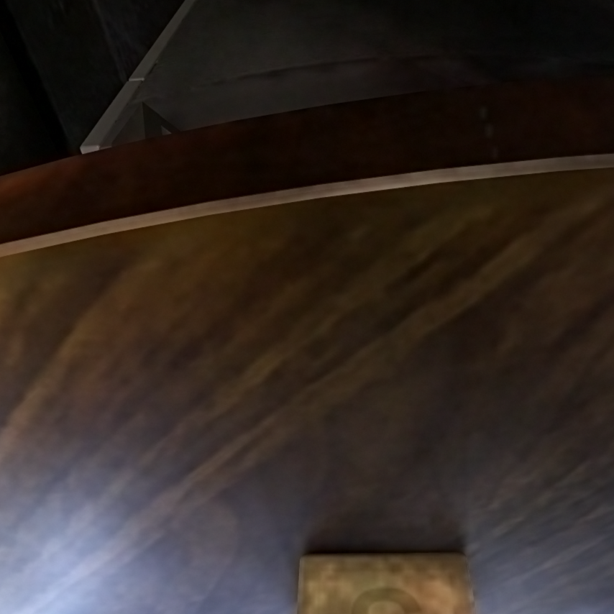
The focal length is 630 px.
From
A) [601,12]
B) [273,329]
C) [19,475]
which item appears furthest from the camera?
[601,12]

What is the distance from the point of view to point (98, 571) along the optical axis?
120 millimetres

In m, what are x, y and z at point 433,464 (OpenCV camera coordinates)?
(0.019, 0.024, 0.095)

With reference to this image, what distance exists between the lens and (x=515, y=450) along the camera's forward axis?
9.2 centimetres

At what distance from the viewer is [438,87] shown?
1.916 feet

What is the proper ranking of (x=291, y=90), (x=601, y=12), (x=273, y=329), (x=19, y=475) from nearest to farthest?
(x=273, y=329)
(x=19, y=475)
(x=291, y=90)
(x=601, y=12)

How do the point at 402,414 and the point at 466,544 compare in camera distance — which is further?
the point at 466,544

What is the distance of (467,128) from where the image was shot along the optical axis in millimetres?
71

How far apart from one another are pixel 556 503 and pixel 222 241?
0.071 m

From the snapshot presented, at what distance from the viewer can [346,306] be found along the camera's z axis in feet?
0.249

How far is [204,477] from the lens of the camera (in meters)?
0.099

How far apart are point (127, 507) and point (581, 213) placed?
0.272 feet

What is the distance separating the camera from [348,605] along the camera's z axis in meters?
0.103

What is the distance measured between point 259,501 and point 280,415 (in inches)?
0.86

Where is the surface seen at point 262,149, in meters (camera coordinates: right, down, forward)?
(-0.005, -0.019, 0.077)

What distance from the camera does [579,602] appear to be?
0.401 feet

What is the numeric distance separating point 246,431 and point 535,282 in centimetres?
4.5

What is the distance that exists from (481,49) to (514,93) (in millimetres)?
640

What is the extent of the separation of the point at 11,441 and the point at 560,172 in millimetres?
83

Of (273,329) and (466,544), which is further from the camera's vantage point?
(466,544)

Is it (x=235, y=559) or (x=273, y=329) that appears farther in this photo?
(x=235, y=559)

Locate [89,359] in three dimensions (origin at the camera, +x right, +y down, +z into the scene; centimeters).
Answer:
(-2.8, 0.7, 8.4)

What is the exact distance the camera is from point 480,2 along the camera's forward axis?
78.7 cm
